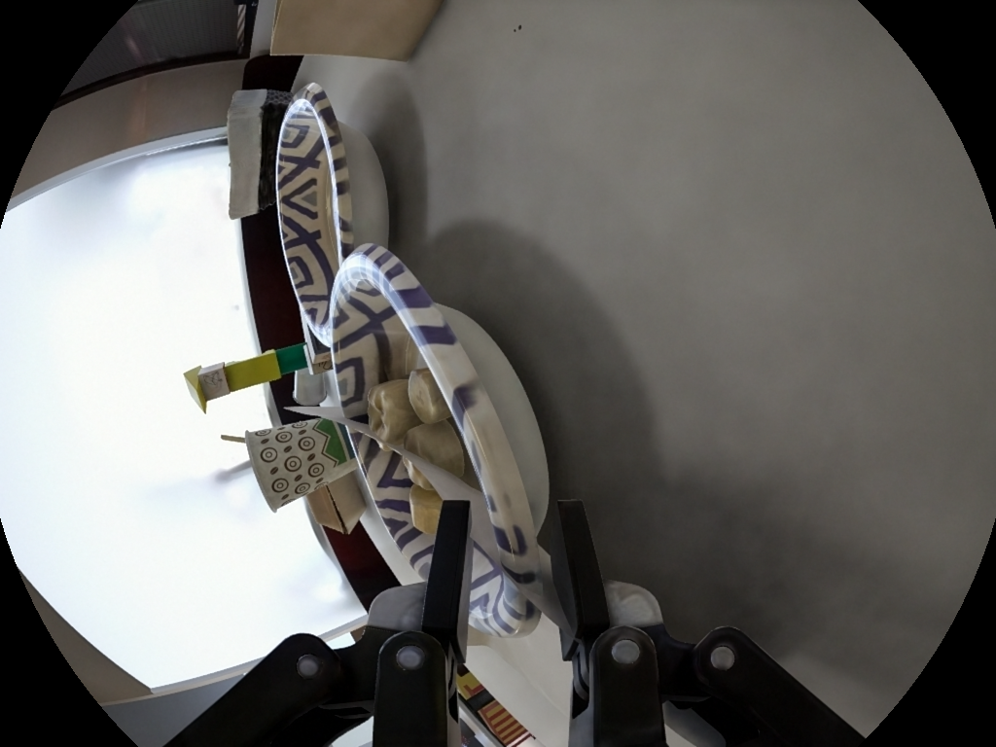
How much should the hand move in the plane normal to the approach direction to point right at the patterned paper bowl located at x=384, y=345? Left: 2.2 in / up: 0.8 in.
How much should the hand move in the plane normal to the approach direction to point right at the spot at x=340, y=4? Left: 2.4 in / up: 6.6 in.
How much should the hand move in the plane normal to the approach direction to point right at the spot at x=429, y=90? Left: 1.2 in / up: 5.2 in.
How much should the hand move in the plane normal to the approach direction to point right at the spot at x=551, y=90? Right: 0.4 in / up: 4.4 in.
The patterned paper cup located at x=303, y=467: nearer than 6.2 in to the end effector's fingertips? Return a boolean. False
